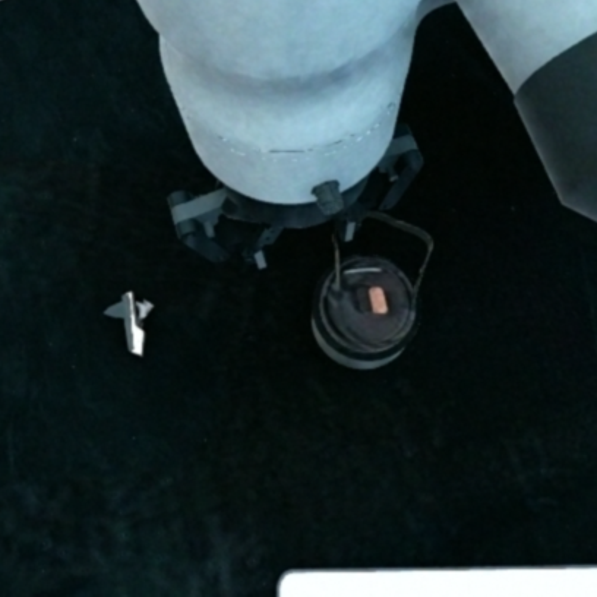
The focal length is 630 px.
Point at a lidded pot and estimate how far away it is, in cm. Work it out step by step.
Pixel: (354, 357)
Opposite edges: (322, 276), (421, 306)
Size in pixels = sqrt((421 - 322)**2 + (306 - 276)**2) = 103 px
Real size ~ 8.6 cm
Distance = focal length * real size / size in pixels = 630 * 8.6 / 103 = 52.6 cm
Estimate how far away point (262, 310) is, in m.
0.587
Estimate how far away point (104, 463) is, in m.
0.546
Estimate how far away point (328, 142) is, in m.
0.209
